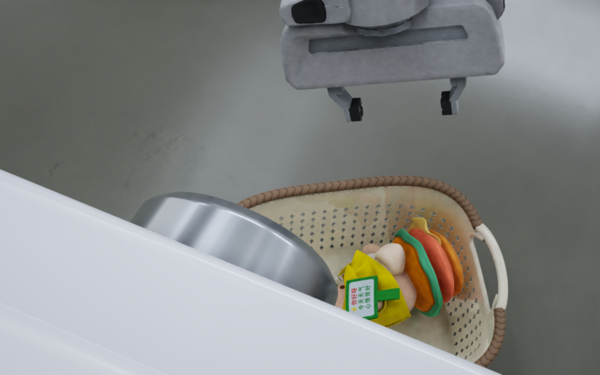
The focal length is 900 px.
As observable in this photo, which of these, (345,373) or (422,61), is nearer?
(345,373)

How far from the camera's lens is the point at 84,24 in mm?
1217

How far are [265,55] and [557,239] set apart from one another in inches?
17.65

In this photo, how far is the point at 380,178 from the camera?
96.2 centimetres

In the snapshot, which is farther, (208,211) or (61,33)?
(61,33)

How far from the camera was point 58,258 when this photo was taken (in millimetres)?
193

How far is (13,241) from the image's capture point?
0.639ft

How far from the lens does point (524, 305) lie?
1.06 metres

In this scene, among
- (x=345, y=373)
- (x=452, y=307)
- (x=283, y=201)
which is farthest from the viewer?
(x=452, y=307)

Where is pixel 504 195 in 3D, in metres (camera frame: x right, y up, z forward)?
(0.257, -0.011, 1.124)

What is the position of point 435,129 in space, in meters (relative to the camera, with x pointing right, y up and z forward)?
(0.175, 0.076, 1.162)

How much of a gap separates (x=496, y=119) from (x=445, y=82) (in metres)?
0.08

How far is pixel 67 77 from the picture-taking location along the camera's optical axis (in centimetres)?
118.1

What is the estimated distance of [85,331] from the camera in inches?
7.35

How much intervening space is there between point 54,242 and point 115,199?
931mm

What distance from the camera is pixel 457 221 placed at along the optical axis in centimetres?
97.7

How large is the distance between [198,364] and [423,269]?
762 mm
